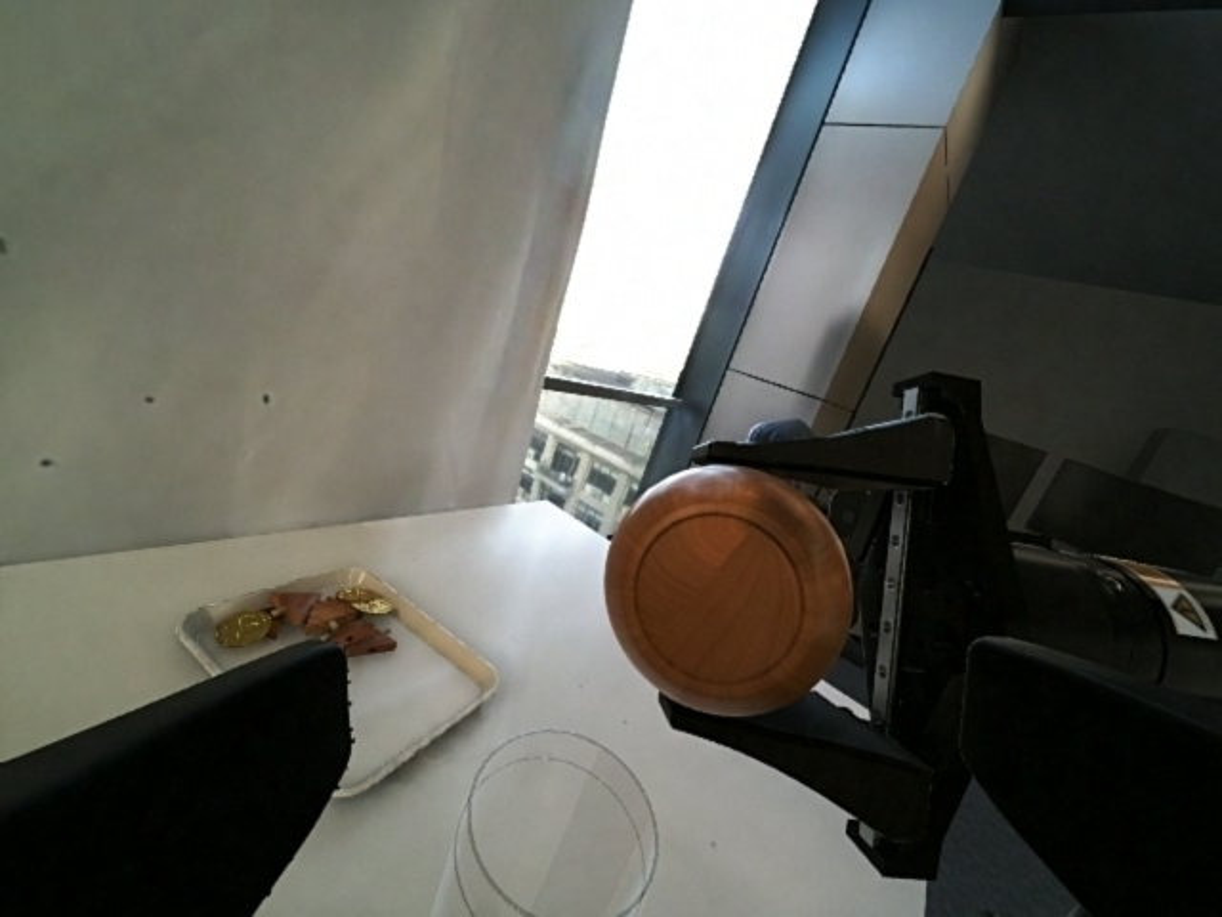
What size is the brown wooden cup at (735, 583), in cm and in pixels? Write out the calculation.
Physical span ≈ 6.8 cm
Opposite edges: (643, 676), (815, 504)
Span in the image = sqrt((815 - 643)^2 + (676 - 504)^2) = 243 px
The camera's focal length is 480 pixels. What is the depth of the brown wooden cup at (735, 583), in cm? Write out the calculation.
Depth = focal length * physical span / span in the image = 480 * 6.8 / 243 = 13.4 cm
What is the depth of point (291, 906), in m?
0.271
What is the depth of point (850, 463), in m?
0.151
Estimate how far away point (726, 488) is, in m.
0.134
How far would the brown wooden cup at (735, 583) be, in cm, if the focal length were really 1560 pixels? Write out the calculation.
Depth = focal length * physical span / span in the image = 1560 * 6.8 / 243 = 43.7 cm
